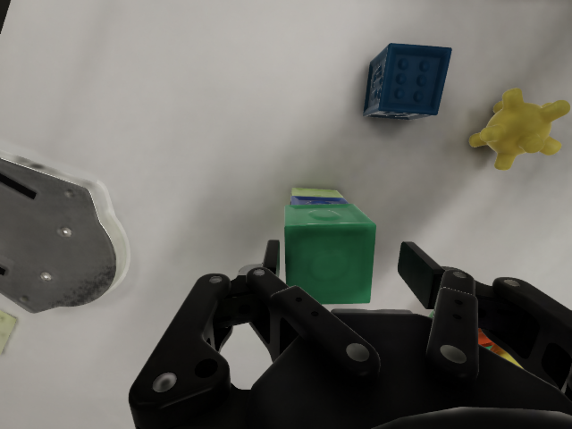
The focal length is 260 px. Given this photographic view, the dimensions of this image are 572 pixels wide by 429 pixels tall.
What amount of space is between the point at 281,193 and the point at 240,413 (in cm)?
25.4

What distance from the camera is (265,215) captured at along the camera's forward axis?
1.040ft

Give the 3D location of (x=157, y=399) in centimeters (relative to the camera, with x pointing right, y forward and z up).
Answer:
(-3.0, 6.1, -4.4)

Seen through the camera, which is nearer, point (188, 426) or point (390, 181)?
point (188, 426)

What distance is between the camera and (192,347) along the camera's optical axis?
76mm

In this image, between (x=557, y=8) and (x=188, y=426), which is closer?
(x=188, y=426)

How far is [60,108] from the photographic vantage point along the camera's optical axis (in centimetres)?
28.0

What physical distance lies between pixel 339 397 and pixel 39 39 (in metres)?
0.394

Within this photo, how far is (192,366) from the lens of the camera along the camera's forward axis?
2.75 inches

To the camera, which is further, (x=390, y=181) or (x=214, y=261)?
(x=214, y=261)

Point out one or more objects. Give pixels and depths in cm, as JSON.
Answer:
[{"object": "blue block", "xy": [403, 94], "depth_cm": 23.0}, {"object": "yellow spiky toy", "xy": [513, 116], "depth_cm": 24.4}, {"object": "green block", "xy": [343, 234], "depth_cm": 15.3}]

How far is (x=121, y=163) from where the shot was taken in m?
0.297

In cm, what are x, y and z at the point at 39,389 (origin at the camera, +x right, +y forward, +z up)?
(-37.2, 39.3, -26.4)

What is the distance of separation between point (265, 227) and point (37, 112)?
0.277 meters

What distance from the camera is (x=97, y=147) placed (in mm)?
292

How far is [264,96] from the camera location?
278 mm

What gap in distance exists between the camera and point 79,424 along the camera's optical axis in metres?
0.416

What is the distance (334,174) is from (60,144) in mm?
311
